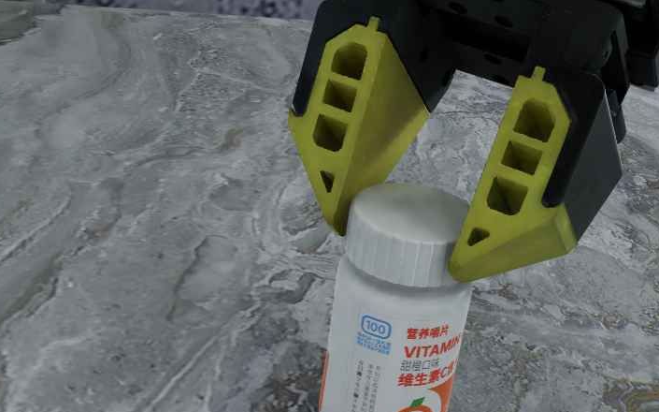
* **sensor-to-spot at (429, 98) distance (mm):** 393
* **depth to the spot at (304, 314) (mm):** 457
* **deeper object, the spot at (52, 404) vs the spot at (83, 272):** spot at (83, 272)
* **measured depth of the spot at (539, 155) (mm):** 331
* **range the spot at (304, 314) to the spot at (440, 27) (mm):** 135
